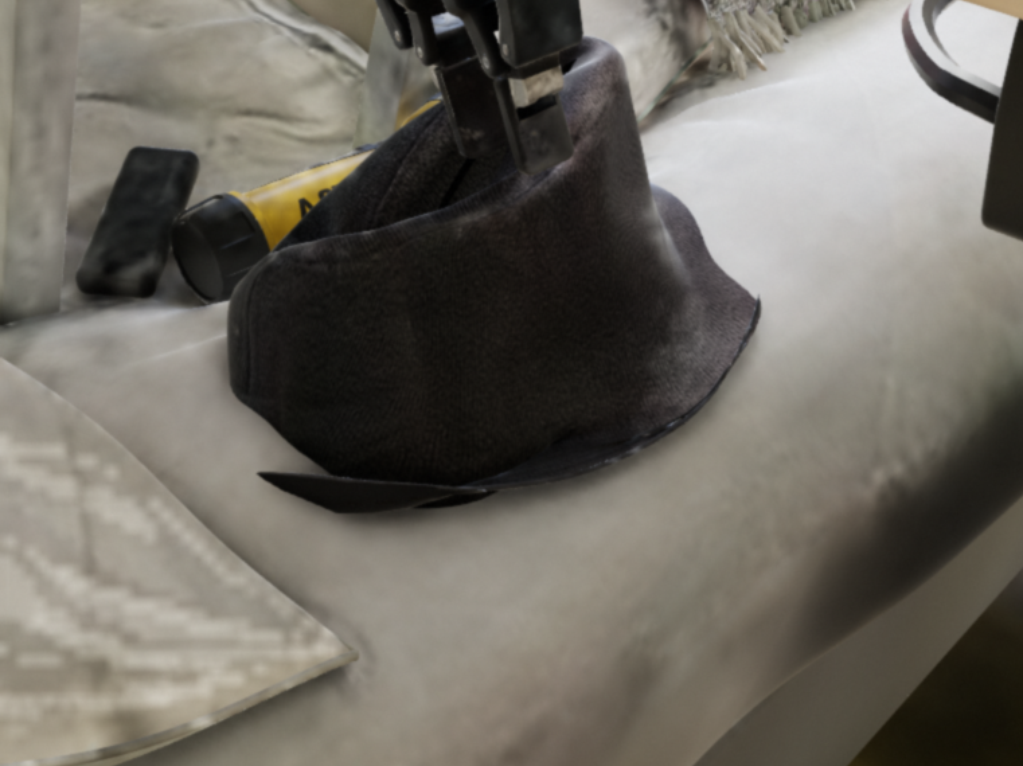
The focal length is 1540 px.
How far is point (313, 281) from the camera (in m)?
0.574
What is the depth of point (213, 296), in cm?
73.5
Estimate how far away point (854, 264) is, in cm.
73.4
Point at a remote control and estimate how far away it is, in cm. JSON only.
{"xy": [144, 192], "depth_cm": 76.8}
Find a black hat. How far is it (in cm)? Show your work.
Location: (526, 367)
Edge pixels: (374, 150), (562, 479)
Size in the image = sqrt((562 - 374)**2 + (479 - 150)**2) = 379 px
Actual size ~ 16.2 cm
Distance from the camera = focal length * actual size / size in the image = 1540 * 16.2 / 379 = 65.8 cm
